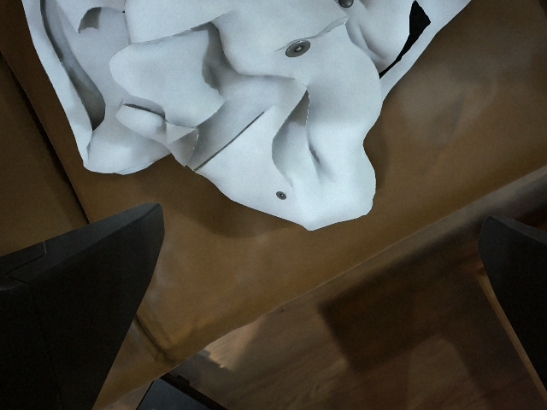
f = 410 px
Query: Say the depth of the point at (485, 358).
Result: 30.8 inches.
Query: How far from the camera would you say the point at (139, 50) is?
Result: 8.0 inches.
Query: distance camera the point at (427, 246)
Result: 30.6 inches.
